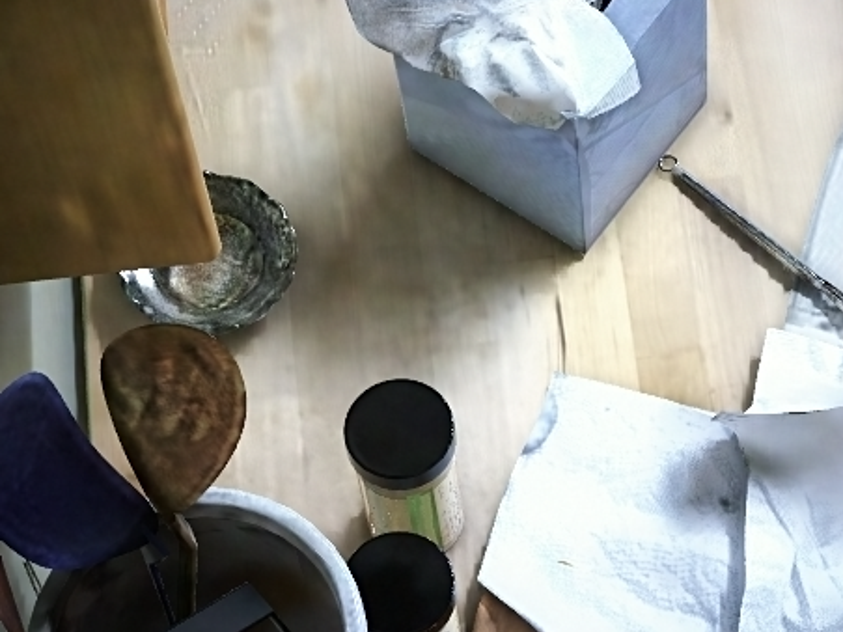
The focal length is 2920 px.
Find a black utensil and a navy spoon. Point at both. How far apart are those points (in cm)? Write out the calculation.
Black utensil: at (226, 621), depth ≈ 121.0 cm
Navy spoon: at (38, 522), depth ≈ 117.0 cm
Offset in the image plane ≈ 8.4 cm
Depth offset = 121.0 - 117.0 = 4.0 cm
Total distance = √(offset in the image plane² + depth offset²) = √(8.4² + 4.0²) = 9.3 cm
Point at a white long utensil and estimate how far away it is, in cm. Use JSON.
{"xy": [842, 211], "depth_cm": 147.1}
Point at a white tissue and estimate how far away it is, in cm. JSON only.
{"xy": [588, 68], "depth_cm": 136.3}
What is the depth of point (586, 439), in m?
1.42
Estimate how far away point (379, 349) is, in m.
1.45
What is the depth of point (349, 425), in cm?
131.9
